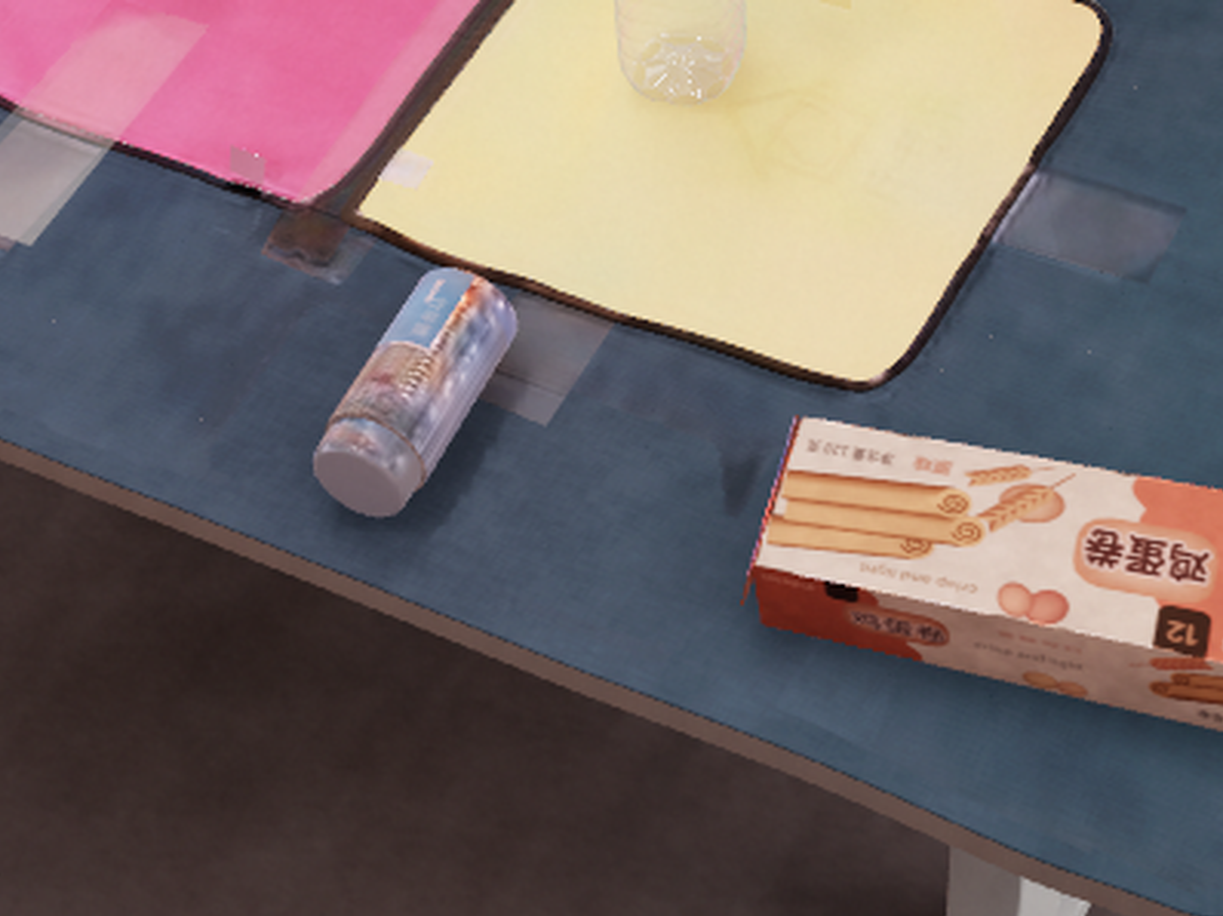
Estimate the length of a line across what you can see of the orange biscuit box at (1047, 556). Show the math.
Actual size ≈ 9.7 cm
Edge pixels: (1018, 684), (1068, 464)
Size in the image = √((1068 - 1018)² + (684 - 464)²) = 226 px
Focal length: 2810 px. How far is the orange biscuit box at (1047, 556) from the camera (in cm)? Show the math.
Distance = focal length × actual size / size in the image = 2810 × 9.7 / 226 = 120.6 cm
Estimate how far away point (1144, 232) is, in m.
1.347
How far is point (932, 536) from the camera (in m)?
1.193
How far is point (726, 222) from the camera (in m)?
1.382
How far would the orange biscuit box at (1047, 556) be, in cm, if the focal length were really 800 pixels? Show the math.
Distance = focal length × actual size / size in the image = 800 × 9.7 / 226 = 34.3 cm
